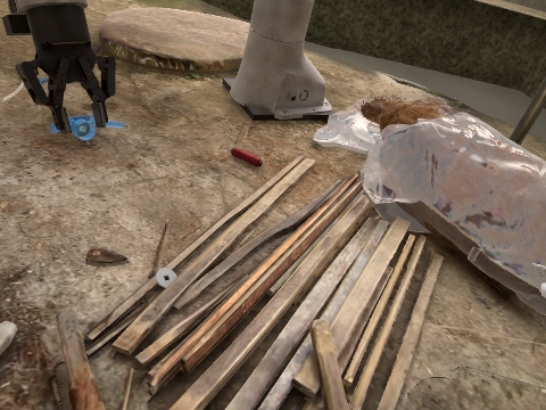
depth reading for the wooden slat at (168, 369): 41.4cm
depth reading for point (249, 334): 47.0cm
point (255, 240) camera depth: 60.7cm
